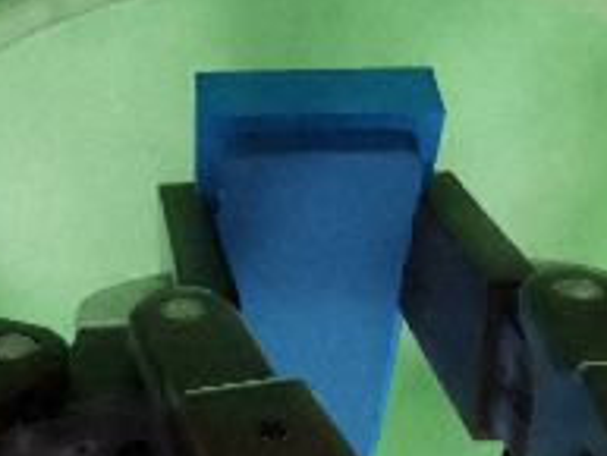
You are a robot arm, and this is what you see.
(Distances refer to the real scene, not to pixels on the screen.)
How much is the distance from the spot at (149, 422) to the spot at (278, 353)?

About 0.060 metres.

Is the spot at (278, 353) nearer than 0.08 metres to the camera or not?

No.

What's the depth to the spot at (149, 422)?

About 0.122 metres.

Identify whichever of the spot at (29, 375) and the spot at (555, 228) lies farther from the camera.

The spot at (555, 228).

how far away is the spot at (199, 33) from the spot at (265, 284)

About 0.049 metres.

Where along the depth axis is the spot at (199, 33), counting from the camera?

About 0.194 metres.

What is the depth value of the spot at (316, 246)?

About 0.165 metres.

